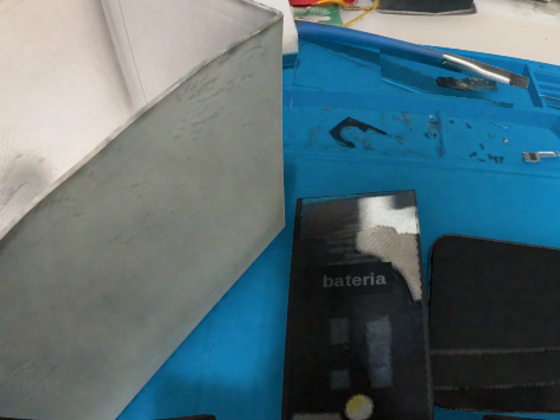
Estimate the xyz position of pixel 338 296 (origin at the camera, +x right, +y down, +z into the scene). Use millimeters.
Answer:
(20, 29, 142)

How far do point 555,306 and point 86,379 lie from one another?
0.155m

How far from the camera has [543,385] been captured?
113mm

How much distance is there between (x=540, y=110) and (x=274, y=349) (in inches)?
6.74

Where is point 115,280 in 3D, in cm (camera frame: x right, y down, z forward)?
(-3.8, 1.6, 9.2)

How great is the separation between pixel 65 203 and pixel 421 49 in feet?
0.578

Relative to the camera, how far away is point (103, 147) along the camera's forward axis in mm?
69

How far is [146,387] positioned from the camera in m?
0.135

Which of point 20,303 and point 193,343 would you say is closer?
point 20,303

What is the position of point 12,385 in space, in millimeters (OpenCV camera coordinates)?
(-60, 38, 76)

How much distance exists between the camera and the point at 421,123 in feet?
0.635

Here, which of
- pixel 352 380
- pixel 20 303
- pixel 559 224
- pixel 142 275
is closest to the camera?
pixel 20 303

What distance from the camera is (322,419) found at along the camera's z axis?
0.120 meters

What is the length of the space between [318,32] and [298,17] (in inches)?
2.18

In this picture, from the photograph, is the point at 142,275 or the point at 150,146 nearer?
the point at 150,146

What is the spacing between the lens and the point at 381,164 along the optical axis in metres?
0.181

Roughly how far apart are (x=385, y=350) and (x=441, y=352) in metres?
0.019

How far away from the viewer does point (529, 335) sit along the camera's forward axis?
0.124 meters

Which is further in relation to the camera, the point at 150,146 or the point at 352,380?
the point at 352,380

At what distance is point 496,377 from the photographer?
118 millimetres

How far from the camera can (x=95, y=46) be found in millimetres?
151

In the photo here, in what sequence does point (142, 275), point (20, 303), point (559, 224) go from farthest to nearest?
point (559, 224)
point (142, 275)
point (20, 303)

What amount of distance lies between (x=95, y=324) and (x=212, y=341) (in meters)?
0.058
